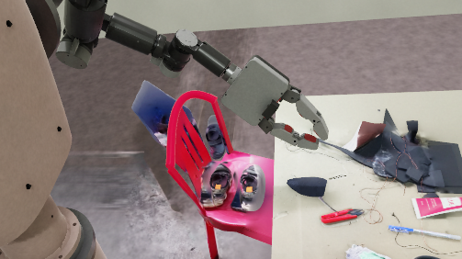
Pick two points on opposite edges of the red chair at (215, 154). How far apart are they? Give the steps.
True size ≈ 54.1 cm
Edge pixels: (187, 91), (253, 238)
Size in pixels = √((253 − 187)² + (238 − 91)²) = 161 px
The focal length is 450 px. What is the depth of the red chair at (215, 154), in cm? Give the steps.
Depth = focal length × true size / size in pixels = 450 × 54.1 / 161 = 151.2 cm
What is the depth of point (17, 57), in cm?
51.3
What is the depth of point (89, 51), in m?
1.027
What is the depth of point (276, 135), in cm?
112.2
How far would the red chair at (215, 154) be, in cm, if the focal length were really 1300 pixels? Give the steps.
Depth = focal length × true size / size in pixels = 1300 × 54.1 / 161 = 436.8 cm
